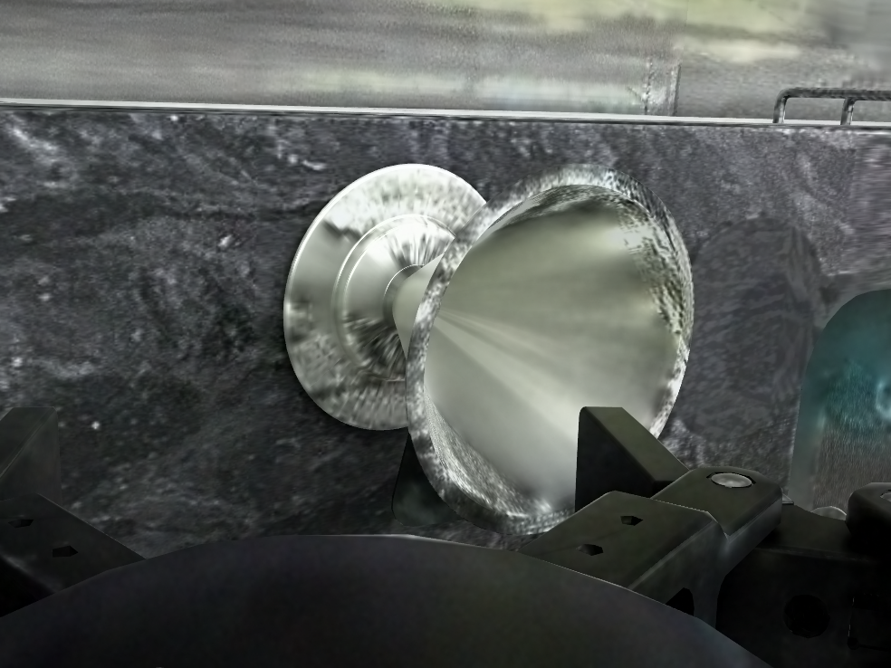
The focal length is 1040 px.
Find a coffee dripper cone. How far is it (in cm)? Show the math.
Pixel: (594, 313)
Endpoints: (287, 349), (689, 349)
Apparent size = 689 − 287 = 402 px
Real size ≈ 12.9 cm
Depth = focal length × real size / apparent size = 1040 × 12.9 / 402 = 33.4 cm
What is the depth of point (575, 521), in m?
0.10
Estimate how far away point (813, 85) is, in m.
1.82
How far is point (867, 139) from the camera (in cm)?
49.6
